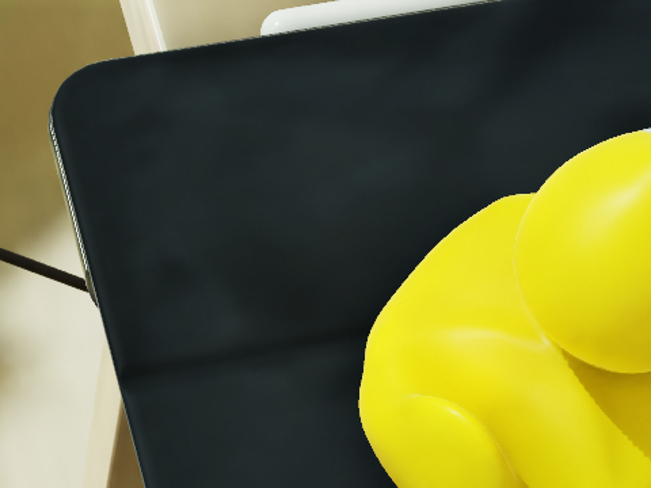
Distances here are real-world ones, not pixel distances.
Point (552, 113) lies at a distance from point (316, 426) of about 3.0 inches.
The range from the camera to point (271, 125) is 18.0 inches.
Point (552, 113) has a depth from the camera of 18.4 inches.
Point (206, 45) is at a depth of 18.3 inches.
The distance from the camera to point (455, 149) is 18.1 inches.
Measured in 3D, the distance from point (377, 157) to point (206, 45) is 1.5 inches.
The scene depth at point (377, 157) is 18.0 inches.
